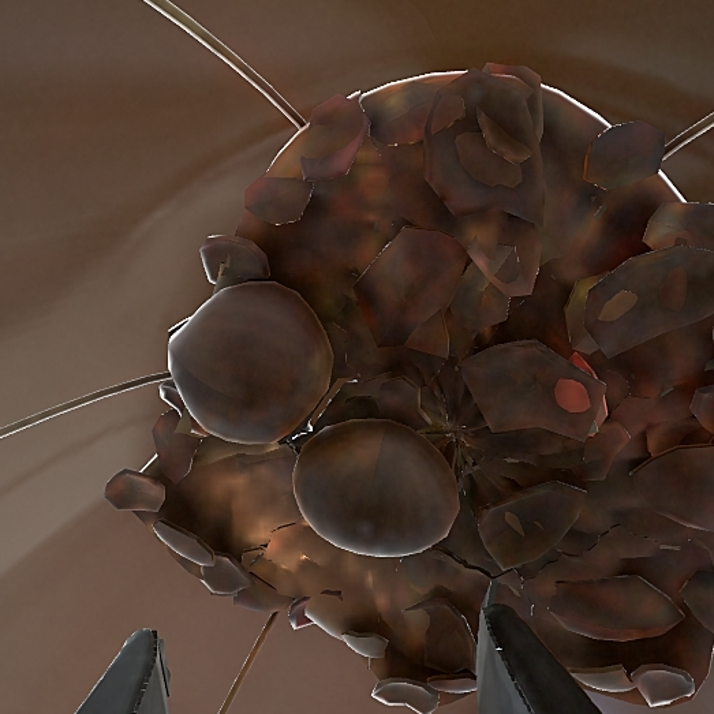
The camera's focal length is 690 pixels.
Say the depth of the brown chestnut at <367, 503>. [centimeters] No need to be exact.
about 11 cm
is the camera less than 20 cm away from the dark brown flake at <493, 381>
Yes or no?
yes
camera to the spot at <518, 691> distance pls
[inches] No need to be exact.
about 3 in
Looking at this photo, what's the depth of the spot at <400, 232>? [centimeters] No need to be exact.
about 11 cm
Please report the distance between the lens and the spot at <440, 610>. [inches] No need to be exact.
about 6 in
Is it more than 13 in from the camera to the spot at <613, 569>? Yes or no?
no
